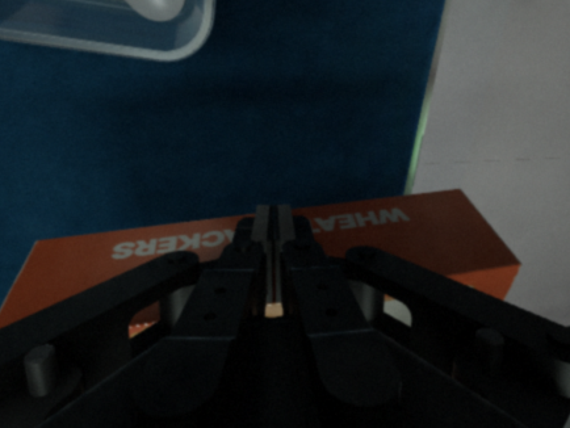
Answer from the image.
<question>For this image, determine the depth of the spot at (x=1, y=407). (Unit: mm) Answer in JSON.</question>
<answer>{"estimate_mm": 75}</answer>
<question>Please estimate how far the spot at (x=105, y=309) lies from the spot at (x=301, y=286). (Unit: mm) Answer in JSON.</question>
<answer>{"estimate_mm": 43}</answer>
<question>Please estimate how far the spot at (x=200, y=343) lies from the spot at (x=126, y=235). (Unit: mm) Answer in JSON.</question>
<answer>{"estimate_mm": 117}</answer>
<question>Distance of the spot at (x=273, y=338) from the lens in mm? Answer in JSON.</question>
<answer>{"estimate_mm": 81}</answer>
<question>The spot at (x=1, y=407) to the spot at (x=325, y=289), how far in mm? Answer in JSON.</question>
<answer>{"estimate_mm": 63}</answer>
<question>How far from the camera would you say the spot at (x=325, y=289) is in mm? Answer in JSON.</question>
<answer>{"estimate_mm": 88}</answer>
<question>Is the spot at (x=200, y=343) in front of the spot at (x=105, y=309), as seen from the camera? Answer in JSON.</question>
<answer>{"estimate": true}</answer>
